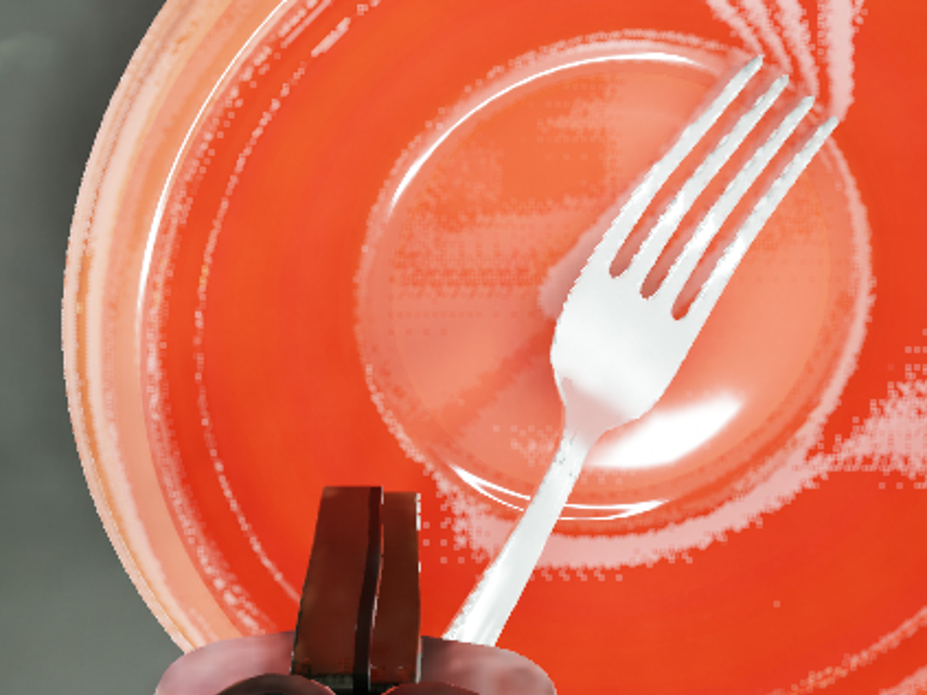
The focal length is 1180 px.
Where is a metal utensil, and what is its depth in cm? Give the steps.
Pixel: (601, 382)
Edge pixels: (558, 318), (666, 388)
Apparent size = √((666 - 558)² + (388 - 318)²) = 129 px
True size ≈ 2.4 cm
Depth = focal length · true size / apparent size = 1180 · 2.4 / 129 = 22.0 cm
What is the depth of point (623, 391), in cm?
21.0
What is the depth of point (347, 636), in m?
0.104
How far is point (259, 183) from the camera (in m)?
0.180
